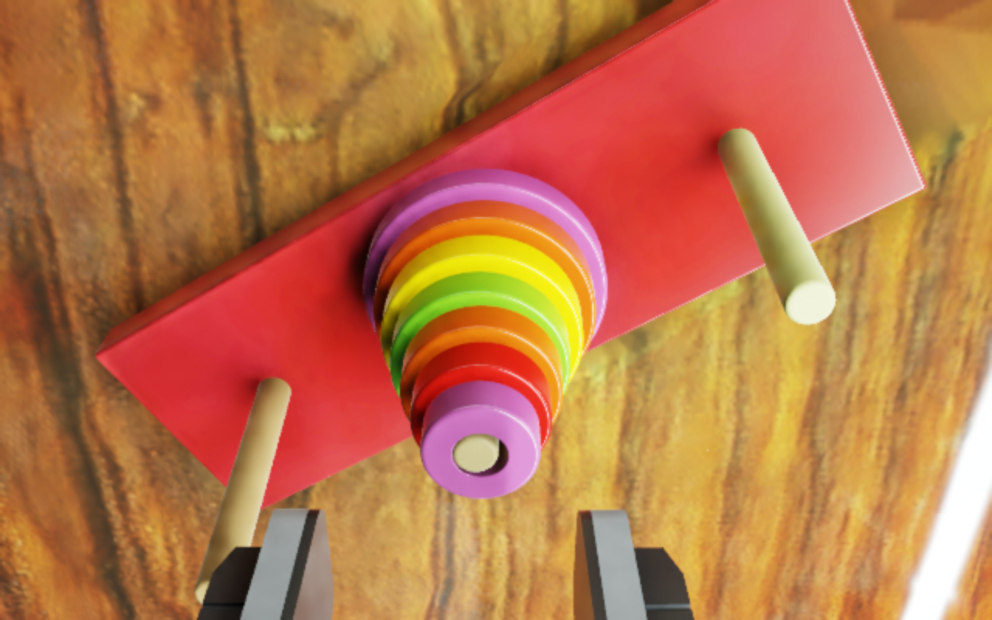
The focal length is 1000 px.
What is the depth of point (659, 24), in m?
0.19
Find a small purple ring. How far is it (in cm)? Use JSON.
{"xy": [496, 408], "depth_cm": 16.4}
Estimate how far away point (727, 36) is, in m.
0.19
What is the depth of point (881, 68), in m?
0.21
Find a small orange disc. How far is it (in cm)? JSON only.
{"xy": [504, 332], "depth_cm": 17.6}
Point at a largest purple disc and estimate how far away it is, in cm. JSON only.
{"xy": [440, 194], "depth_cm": 20.0}
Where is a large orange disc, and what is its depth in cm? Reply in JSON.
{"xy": [465, 222], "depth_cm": 19.3}
